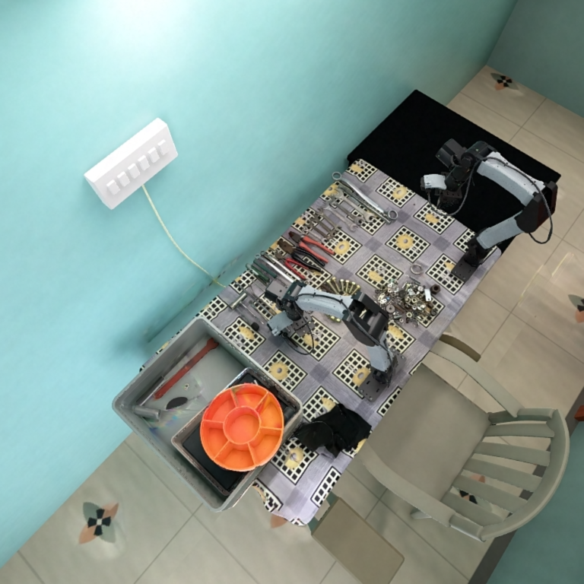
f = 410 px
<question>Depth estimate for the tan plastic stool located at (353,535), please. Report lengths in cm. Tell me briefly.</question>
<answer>Depth: 144 centimetres.</answer>
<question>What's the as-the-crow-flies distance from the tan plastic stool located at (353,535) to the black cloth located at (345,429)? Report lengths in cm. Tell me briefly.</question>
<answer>Approximately 43 centimetres.</answer>
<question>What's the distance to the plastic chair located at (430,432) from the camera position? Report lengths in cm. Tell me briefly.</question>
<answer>The camera is 159 centimetres from the plastic chair located at (430,432).</answer>
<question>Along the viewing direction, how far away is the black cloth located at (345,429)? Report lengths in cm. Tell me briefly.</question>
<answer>I'd say 133 centimetres.</answer>
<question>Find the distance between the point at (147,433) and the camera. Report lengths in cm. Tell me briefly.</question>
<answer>Somewhere near 124 centimetres.</answer>
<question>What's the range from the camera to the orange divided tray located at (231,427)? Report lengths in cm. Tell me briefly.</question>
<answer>121 centimetres, roughly.</answer>
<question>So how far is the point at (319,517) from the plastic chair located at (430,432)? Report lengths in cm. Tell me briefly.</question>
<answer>About 68 centimetres.</answer>
